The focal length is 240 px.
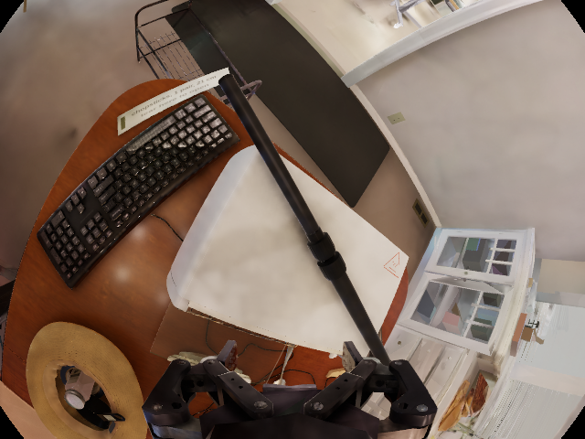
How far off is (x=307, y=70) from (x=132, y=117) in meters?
1.44

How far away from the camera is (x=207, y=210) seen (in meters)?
0.30

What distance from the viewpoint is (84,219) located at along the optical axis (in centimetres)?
31.6

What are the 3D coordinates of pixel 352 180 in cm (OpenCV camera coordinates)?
(42.0, -27.3, 162.6)

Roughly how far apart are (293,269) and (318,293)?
5.5 centimetres

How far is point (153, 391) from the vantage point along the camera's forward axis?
0.09 metres

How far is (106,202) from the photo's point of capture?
1.107ft

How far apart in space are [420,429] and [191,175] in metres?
0.46

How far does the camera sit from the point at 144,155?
37.0 cm

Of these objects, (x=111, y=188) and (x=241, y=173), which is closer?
(x=241, y=173)

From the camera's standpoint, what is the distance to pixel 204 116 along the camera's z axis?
16.45 inches

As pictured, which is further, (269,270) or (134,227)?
(134,227)

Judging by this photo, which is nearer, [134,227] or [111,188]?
[111,188]

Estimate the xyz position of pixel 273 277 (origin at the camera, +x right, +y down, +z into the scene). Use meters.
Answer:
(-0.023, 0.072, 0.290)

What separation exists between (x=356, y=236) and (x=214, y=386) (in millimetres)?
287

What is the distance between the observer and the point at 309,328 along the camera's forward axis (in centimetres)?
31.6

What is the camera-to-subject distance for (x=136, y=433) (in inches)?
9.91
